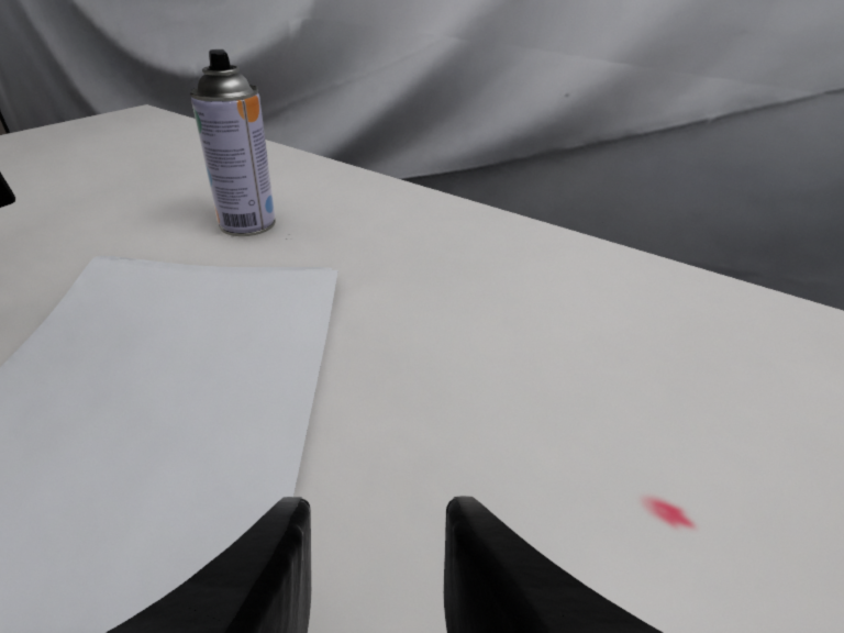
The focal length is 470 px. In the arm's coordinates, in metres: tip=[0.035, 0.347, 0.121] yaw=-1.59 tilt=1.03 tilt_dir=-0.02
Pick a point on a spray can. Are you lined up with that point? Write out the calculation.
Spray can: pixel (233, 197)
Where the gripper would land, going straight down: below the picture
Offset right in the picture: about -0.131 m
Offset up in the picture: about 0.382 m
Picture right, in the arm's axes = (cos(yaw), sin(yaw)) = (cos(-1.59), sin(-1.59)) = (-0.019, -1.000)
Picture up, in the arm's axes = (-sin(yaw), cos(yaw)) = (1.000, -0.019)
Move = offset right * picture right + offset up * picture up = -0.131 * (-0.019, -1.000) + 0.382 * (1.000, -0.019) = (0.384, 0.124) m
New position = tip + move = (0.035, 0.347) + (0.384, 0.124) = (0.419, 0.471) m
Distance to move = sqrt(0.384^2 + 0.124^2) = 0.404 m
Lined up (within 0.02 m)? 0.404 >= 0.02, so no
